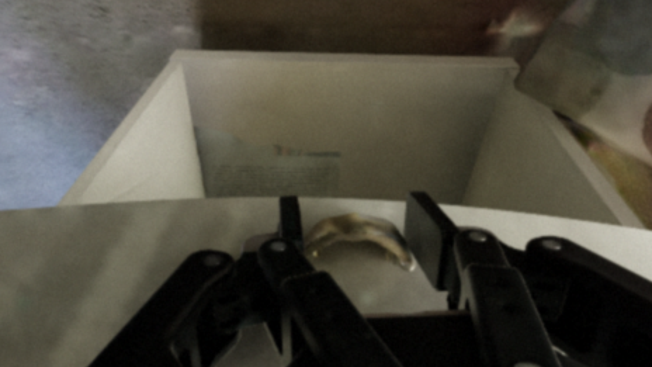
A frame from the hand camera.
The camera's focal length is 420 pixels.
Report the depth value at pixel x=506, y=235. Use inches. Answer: 7.3 in.
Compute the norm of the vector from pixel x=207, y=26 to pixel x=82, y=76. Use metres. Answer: 0.243 m.
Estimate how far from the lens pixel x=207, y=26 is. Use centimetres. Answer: 64.0 cm.
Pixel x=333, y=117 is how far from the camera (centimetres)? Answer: 59.2 cm.
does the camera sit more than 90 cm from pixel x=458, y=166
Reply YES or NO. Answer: NO.
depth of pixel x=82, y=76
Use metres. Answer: 0.691 m.
